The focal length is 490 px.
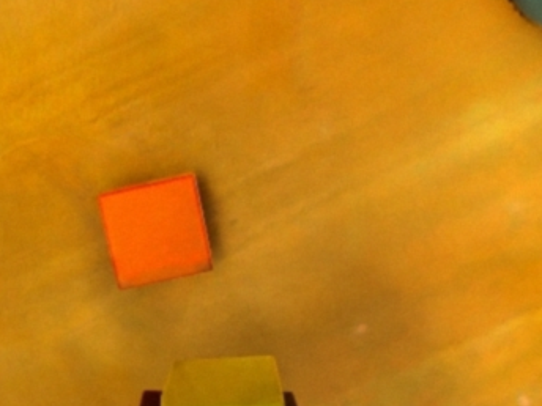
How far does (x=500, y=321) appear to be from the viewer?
0.23 meters

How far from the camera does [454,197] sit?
8.70 inches

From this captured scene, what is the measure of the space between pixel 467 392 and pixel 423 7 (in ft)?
0.56

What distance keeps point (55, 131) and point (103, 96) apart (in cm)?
2.5

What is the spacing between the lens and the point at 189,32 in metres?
0.20

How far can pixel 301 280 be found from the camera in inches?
8.51

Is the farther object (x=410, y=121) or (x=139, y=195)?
(x=410, y=121)

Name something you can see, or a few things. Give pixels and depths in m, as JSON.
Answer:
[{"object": "red box", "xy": [163, 208], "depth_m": 0.175}]

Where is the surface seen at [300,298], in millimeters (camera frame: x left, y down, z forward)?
(-12, 42, 217)

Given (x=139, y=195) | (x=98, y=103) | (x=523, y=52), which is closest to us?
(x=139, y=195)

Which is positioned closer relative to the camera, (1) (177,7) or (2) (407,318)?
(1) (177,7)

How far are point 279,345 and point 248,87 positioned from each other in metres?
0.11

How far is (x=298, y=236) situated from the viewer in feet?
0.70

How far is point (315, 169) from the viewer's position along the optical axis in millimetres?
212

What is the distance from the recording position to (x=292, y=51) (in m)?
0.20

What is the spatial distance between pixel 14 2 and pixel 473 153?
0.662ft

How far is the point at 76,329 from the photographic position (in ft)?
0.67

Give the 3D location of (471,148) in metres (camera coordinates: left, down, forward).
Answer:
(-0.084, -0.023, 0.220)
